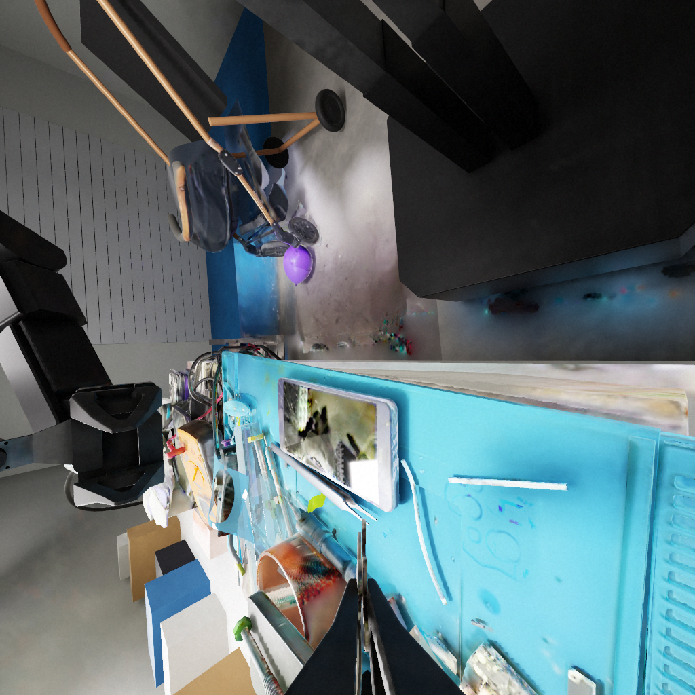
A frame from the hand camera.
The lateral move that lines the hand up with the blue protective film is 123 mm to the left.
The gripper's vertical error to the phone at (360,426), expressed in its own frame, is 45 mm up.
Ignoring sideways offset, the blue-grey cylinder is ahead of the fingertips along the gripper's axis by 110 mm.
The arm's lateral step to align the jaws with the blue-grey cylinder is 24 mm to the left.
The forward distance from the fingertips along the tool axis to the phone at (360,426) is 80 mm.
